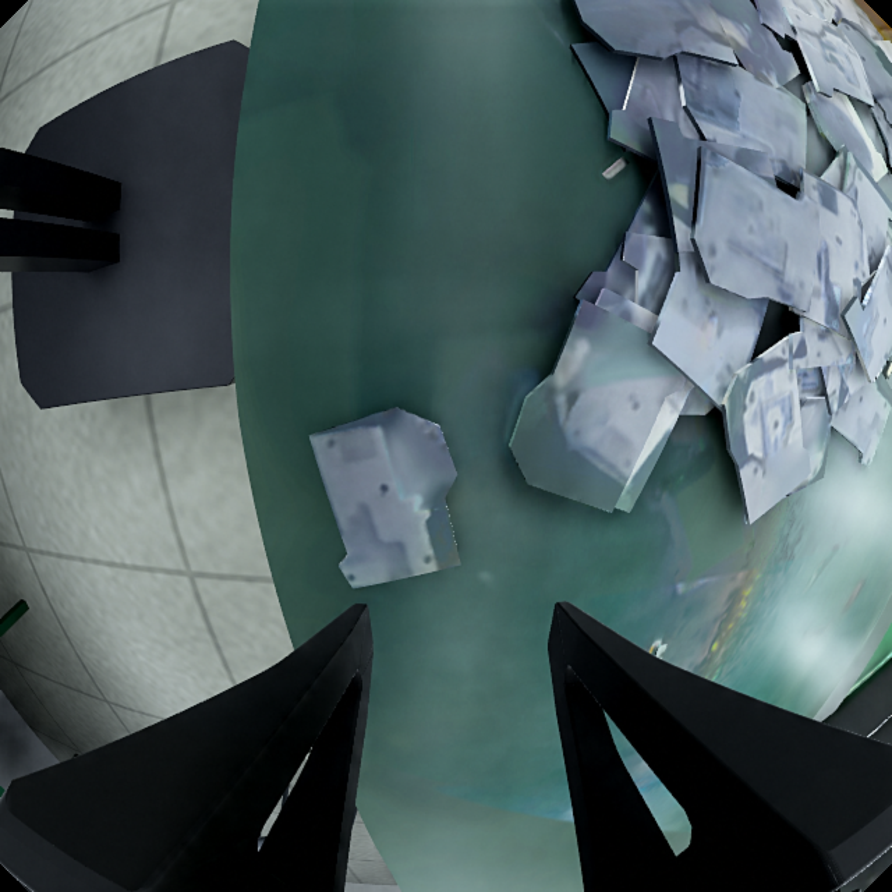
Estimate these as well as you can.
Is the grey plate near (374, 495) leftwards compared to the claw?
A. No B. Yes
B.
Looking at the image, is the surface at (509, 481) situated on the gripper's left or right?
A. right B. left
A.
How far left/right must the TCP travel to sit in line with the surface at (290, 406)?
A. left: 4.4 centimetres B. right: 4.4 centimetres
A.
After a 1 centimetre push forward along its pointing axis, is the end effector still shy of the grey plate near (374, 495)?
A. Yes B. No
A.
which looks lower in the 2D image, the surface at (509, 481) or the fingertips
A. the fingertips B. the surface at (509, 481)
A.
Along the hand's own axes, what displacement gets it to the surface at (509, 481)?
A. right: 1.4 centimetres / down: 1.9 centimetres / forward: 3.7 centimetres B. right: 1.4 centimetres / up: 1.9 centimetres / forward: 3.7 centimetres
B.
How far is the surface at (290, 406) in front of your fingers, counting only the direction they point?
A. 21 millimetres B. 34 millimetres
B.
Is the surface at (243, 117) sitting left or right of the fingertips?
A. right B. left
B.
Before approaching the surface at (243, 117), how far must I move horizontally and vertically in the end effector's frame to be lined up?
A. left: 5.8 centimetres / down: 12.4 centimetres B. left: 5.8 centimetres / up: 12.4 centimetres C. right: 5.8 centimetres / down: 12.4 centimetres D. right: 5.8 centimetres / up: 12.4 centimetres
B.
